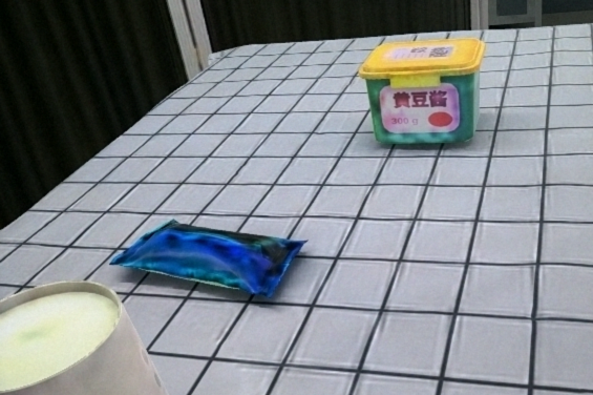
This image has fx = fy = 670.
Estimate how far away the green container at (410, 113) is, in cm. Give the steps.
True size ≈ 8.2 cm
Edge pixels: (370, 114), (479, 105)
Size in the image = sqrt((479 - 370)^2 + (114 - 105)^2) = 109 px
Distance from the camera = focal length * true size / size in the image = 670 * 8.2 / 109 = 50.4 cm
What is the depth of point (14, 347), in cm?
20.3
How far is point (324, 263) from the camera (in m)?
0.39
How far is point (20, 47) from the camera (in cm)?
89.2
